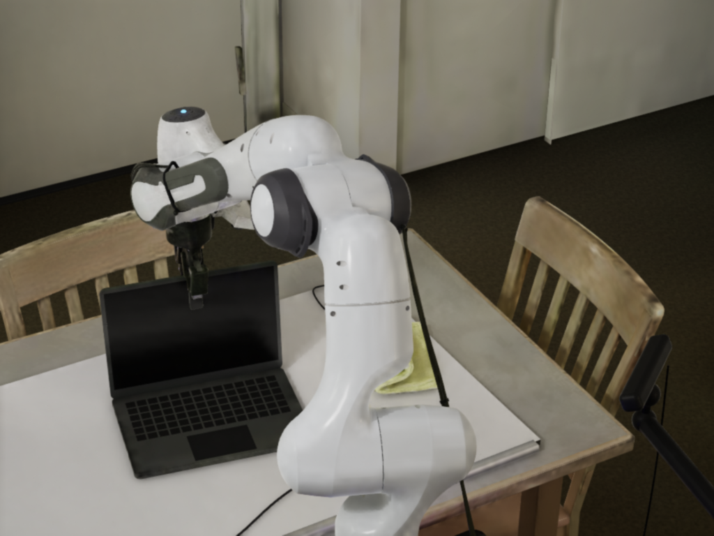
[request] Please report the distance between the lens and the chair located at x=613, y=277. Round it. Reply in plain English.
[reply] The depth of the chair located at x=613, y=277 is 2.8m.
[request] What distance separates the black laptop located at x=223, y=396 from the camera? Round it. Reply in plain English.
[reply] Seen from the camera, the black laptop located at x=223, y=396 lies at a depth of 2.7m.
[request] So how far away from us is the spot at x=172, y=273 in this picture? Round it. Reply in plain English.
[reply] From the viewpoint of this photo, the spot at x=172, y=273 is 4.4m away.
